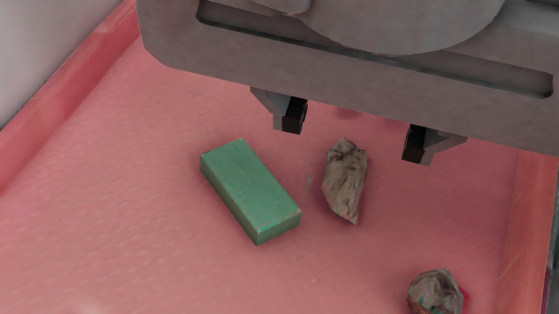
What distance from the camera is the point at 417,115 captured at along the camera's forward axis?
28.6 centimetres

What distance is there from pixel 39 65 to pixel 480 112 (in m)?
0.254

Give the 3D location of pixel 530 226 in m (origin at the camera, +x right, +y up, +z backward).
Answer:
(0.139, -0.038, -0.365)

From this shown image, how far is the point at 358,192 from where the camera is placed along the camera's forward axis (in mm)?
376

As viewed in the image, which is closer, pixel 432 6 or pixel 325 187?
pixel 432 6

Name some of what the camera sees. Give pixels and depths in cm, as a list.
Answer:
- green block [236, 166]: 37.1 cm

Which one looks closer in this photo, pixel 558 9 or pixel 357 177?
pixel 558 9

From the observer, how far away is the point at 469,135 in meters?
0.288

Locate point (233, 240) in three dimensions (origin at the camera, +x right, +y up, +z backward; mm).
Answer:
(-25, -45, -355)

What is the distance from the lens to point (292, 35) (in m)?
0.268

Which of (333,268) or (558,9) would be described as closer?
(558,9)

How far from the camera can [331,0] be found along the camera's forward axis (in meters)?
0.207

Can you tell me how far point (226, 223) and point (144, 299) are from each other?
6.2 centimetres

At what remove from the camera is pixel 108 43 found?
433 millimetres

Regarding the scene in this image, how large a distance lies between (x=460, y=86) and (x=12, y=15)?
23.3 cm

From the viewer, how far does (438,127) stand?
0.950 ft

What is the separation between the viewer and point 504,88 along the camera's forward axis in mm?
258

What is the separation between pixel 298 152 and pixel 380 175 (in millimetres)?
51
